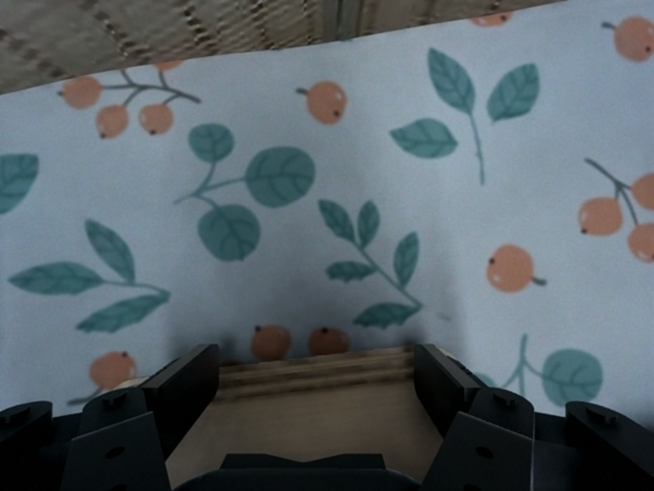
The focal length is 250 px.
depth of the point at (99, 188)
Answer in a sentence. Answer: Relative to the camera, the point at (99, 188) sits at a depth of 129 mm.
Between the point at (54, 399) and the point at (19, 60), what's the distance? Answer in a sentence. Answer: As the crow flies, the point at (54, 399) to the point at (19, 60) is 276 mm.
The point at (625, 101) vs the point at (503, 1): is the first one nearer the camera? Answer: yes
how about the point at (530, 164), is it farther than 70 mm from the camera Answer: yes
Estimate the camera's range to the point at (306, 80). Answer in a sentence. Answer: In camera coordinates, the point at (306, 80) has a depth of 129 mm.
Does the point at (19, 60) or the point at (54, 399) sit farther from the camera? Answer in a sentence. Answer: Measured from the camera, the farther of the point at (19, 60) and the point at (54, 399) is the point at (19, 60).
